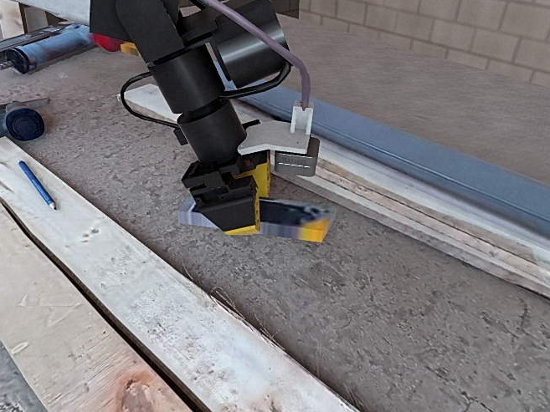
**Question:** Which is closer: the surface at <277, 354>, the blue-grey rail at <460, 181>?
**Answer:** the surface at <277, 354>

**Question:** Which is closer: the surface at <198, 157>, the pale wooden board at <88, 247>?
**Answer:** the surface at <198, 157>

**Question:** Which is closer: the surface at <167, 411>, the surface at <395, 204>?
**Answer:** the surface at <167, 411>

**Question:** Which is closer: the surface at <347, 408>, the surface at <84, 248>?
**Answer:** the surface at <347, 408>

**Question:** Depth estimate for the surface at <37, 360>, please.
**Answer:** about 37.5 cm

